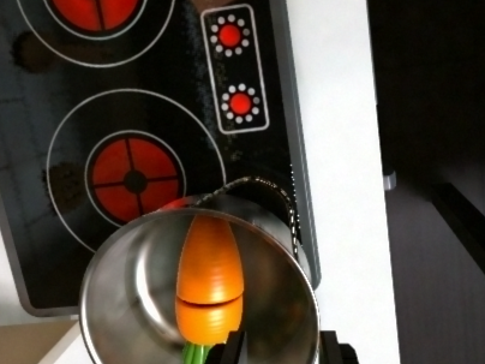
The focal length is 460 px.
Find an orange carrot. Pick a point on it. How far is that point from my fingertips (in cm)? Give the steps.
Where the fingertips would meet: pixel (282, 359), depth: about 18.6 cm
Orange carrot: pixel (214, 269), depth: about 23.6 cm
Forward = object depth - fingertip depth = 23.6 - 18.6 = 5.0 cm
Right of the fingertips: about -3.6 cm
Down from the fingertips: about -2.5 cm
Total distance = sqrt(forward^2 + right^2 + down^2) = sqrt(5.0^2 + (-3.6)^2 + (-2.5)^2) = 6.6 cm
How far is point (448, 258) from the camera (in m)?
0.844
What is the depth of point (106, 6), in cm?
24.6
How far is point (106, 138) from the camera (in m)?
0.262
